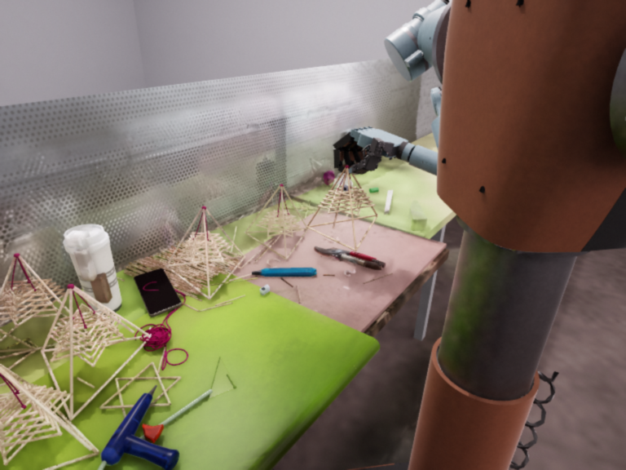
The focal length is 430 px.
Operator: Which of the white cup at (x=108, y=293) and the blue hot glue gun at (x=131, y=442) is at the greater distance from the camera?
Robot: The white cup
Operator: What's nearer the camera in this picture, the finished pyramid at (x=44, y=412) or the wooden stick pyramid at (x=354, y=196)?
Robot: The finished pyramid
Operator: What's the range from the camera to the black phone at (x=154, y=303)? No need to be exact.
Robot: 93 cm
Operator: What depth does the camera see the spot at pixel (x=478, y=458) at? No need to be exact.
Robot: 64 cm
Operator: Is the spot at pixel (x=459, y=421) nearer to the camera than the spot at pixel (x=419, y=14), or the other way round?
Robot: The spot at pixel (x=459, y=421)
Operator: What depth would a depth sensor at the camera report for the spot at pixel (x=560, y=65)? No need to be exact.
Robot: 34 cm
